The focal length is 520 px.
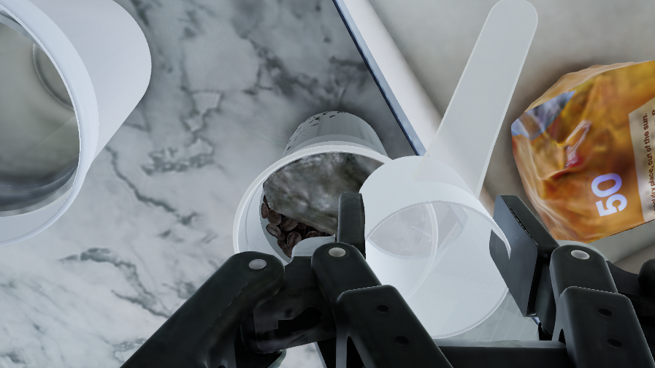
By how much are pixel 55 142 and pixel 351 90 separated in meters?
0.181

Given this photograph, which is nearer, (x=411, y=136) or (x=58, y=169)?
(x=411, y=136)

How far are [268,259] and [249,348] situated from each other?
2.2 centimetres

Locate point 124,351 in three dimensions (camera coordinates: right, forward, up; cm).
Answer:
(-16.7, 42.9, -13.8)

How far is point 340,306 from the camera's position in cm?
10.2

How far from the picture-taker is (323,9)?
1.055ft

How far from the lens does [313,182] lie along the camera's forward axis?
237 mm

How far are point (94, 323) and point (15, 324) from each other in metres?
0.063

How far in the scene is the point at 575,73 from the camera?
12.58 inches

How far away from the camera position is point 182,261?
395 millimetres

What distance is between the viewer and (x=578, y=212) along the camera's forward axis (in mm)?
304

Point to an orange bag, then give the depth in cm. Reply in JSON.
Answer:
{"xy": [585, 152], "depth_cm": 28.6}

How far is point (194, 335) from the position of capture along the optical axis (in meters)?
0.095

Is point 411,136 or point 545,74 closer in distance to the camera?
point 411,136

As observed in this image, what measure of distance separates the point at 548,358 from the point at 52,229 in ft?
1.241

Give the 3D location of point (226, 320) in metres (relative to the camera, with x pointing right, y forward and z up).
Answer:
(-0.019, 0.101, -0.026)

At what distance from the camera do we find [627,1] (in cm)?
31.6

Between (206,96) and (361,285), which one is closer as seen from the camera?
(361,285)
